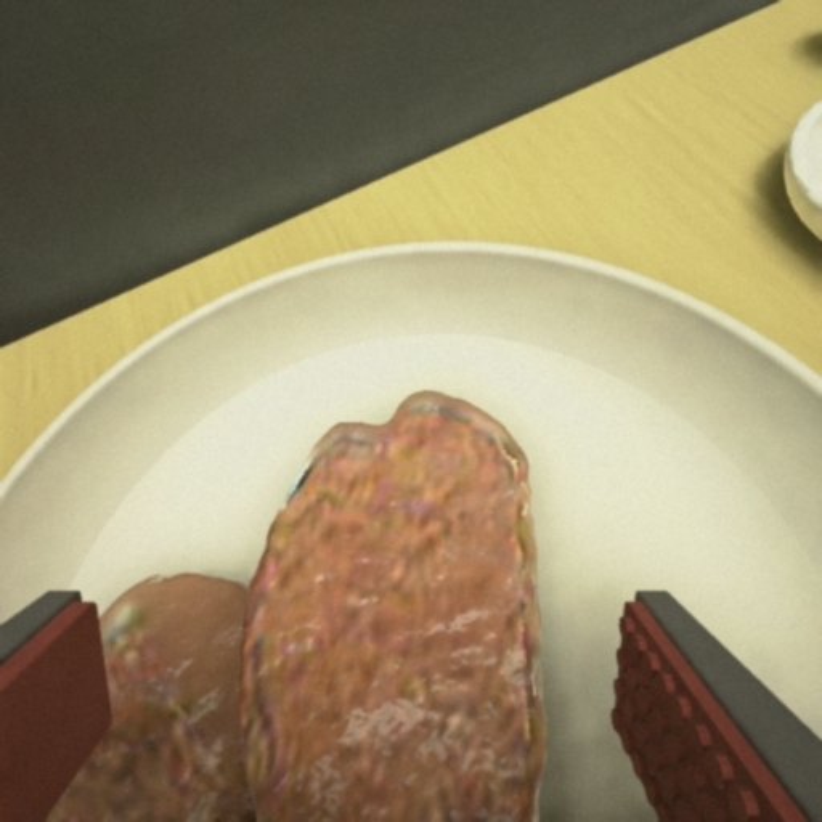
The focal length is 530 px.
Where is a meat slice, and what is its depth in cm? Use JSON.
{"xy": [354, 631], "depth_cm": 10.8}
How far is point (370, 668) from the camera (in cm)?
10.3
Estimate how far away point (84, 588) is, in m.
0.140
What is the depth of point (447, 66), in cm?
25.2
